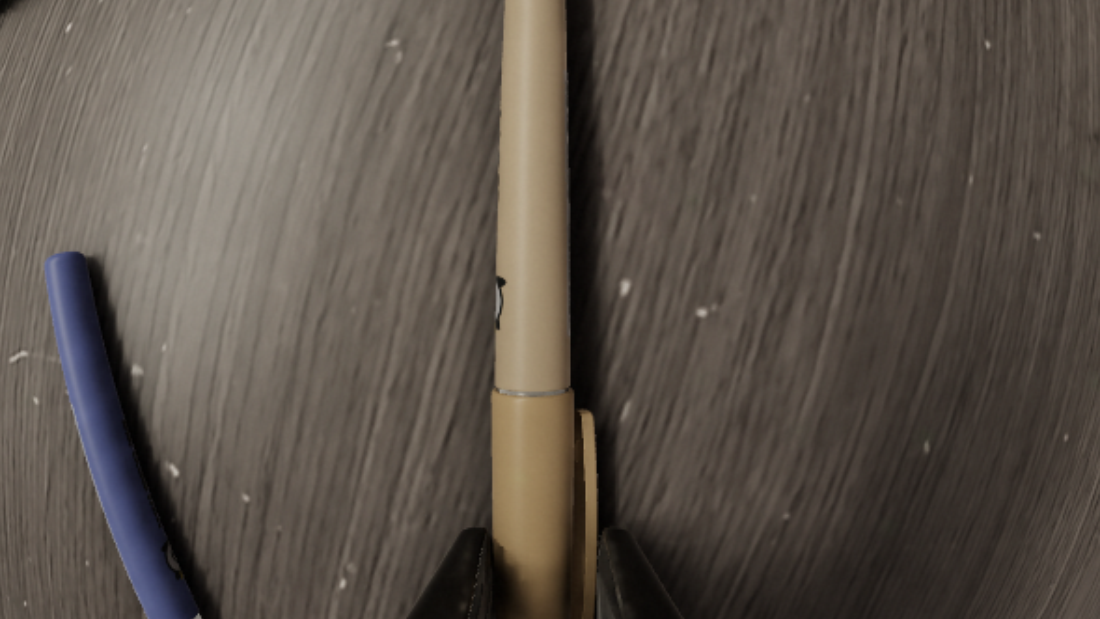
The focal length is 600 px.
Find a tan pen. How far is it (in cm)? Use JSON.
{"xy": [543, 56], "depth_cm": 9.1}
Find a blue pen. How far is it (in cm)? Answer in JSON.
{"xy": [168, 616], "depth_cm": 9.0}
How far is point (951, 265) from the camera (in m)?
0.103
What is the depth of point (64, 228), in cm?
10.2
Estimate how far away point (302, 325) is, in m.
0.102
